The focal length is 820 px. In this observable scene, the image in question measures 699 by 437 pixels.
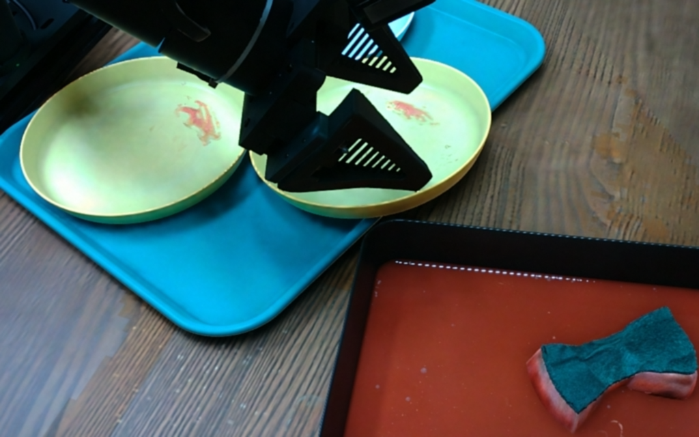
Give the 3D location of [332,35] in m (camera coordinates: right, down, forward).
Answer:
(-0.009, -0.095, 0.429)

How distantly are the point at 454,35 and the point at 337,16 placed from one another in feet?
1.081

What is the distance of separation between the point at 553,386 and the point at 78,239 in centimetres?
33.9

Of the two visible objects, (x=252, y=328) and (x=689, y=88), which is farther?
(x=689, y=88)

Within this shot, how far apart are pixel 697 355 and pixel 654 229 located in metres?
0.110

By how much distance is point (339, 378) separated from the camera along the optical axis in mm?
479

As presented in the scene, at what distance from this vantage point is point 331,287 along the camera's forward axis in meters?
0.567

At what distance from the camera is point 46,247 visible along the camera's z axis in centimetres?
60.8

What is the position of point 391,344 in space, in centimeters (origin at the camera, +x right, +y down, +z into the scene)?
(2.7, 8.0, 52.3)

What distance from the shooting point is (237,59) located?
414 mm

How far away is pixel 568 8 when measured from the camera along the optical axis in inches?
30.12

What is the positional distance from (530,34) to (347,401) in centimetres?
38.4

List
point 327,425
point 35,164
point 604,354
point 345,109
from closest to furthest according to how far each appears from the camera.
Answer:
point 345,109 < point 327,425 < point 604,354 < point 35,164

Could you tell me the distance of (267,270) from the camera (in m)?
0.576

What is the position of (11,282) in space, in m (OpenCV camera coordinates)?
(-0.241, 0.046, 0.588)

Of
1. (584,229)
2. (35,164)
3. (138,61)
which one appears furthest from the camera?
(138,61)

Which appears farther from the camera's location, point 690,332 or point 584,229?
point 584,229

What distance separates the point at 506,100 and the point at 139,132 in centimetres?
30.4

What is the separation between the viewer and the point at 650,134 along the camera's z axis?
0.648 meters

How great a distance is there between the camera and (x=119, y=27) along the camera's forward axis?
0.409 m

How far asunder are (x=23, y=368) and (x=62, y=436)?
0.062 meters

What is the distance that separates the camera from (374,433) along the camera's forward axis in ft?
1.585

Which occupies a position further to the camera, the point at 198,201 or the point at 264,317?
the point at 198,201
